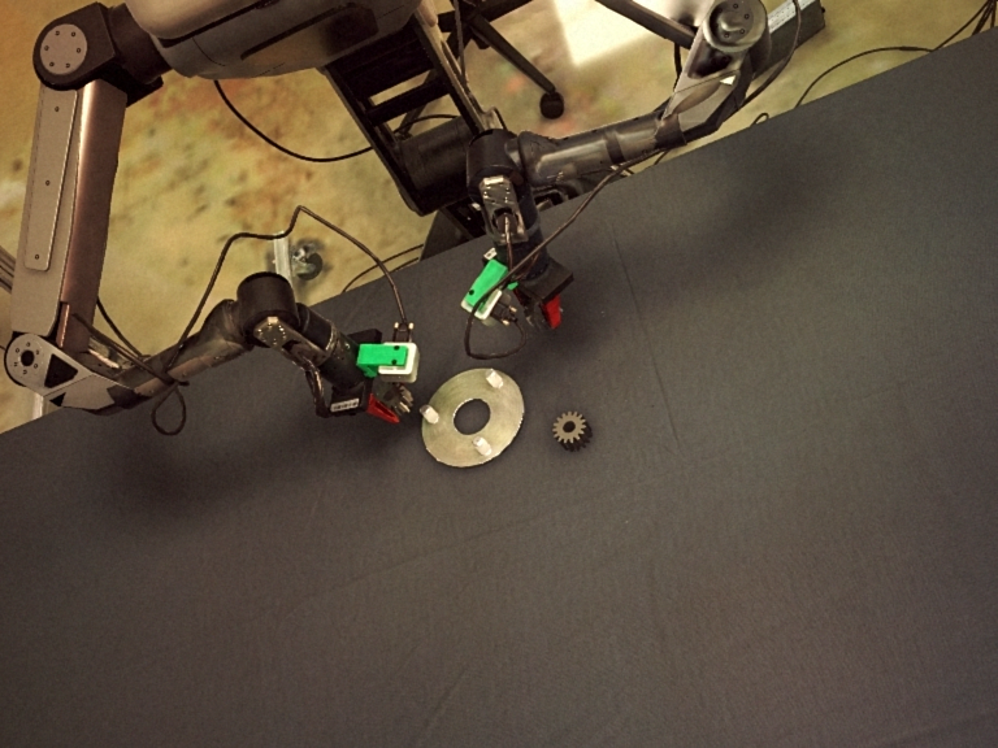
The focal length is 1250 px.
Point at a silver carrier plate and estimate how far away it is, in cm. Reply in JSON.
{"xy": [481, 387], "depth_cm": 157.6}
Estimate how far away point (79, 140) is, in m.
1.425
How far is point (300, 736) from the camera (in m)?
1.443
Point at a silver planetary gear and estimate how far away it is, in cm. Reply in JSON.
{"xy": [568, 436], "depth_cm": 147.1}
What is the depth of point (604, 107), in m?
2.974
